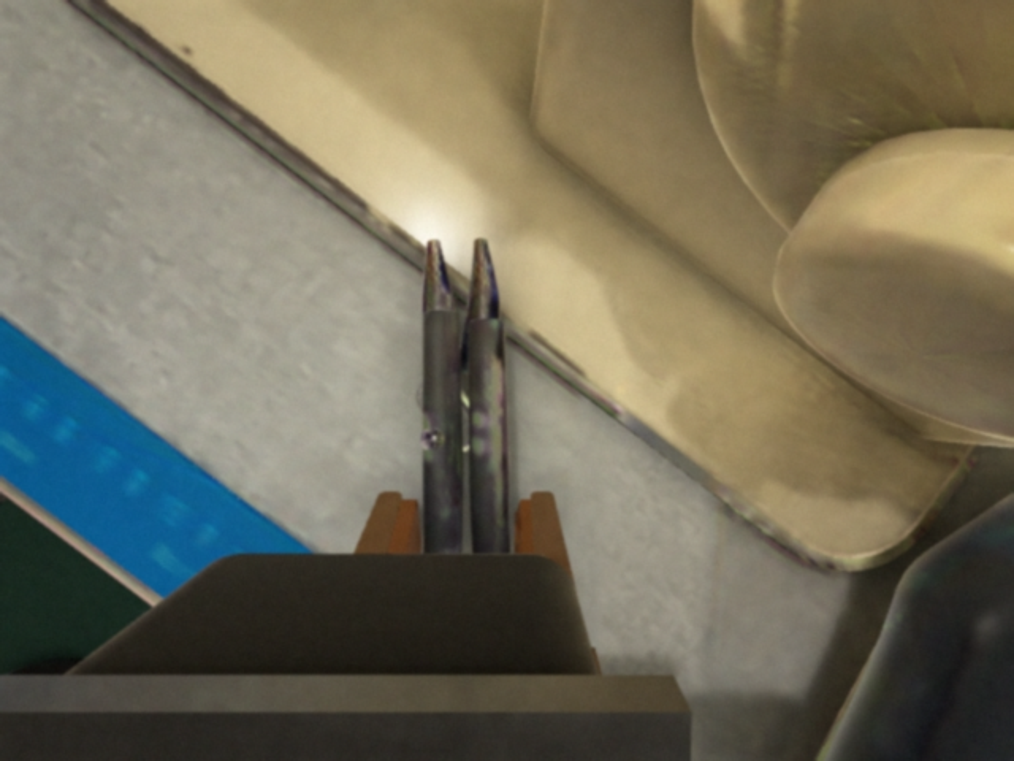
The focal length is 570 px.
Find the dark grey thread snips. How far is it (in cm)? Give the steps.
Pixel: (436, 308)
Edge pixels: (423, 397), (506, 395)
Apparent size = √((506 - 423)² + (397 - 395)²) = 83 px
Real size ≈ 1.6 cm
Distance = focal length × real size / apparent size = 570 × 1.6 / 83 = 11.0 cm
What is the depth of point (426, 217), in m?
0.133
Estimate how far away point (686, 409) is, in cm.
13.4
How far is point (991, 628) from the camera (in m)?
0.100
